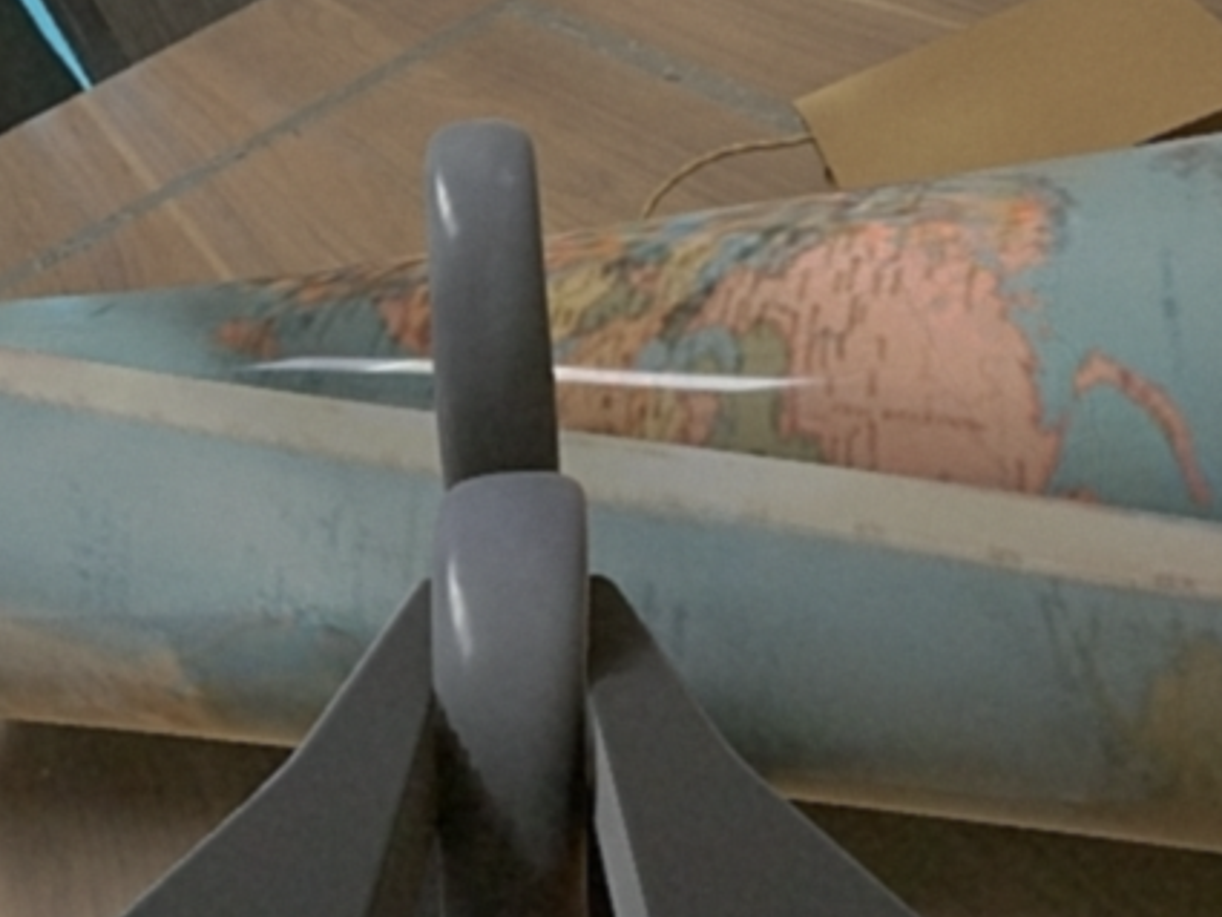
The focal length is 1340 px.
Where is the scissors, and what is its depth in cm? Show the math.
Position in the image: (524, 504)
Opposite edges: (431, 596), (589, 593)
Size in the image = √((589 - 431)² + (596 - 593)²) = 158 px
True size ≈ 1.1 cm
Distance = focal length · true size / size in the image = 1340 · 1.1 / 158 = 9.3 cm
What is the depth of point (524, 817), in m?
0.09
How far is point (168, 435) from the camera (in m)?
0.31
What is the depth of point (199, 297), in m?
0.39
